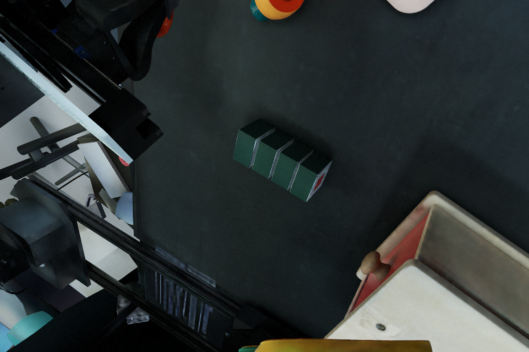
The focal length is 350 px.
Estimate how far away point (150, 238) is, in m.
0.594
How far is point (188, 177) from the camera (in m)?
0.476
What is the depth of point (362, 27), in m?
0.290
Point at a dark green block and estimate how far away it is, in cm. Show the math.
Pixel: (316, 170)
Edges: (299, 198), (320, 152)
Span in the image = √((320 − 299)² + (198 − 152)²) = 51 px
Actual span ≈ 5.2 cm
Distance from the camera = focal length × actual span / span in the image = 350 × 5.2 / 51 = 35.7 cm
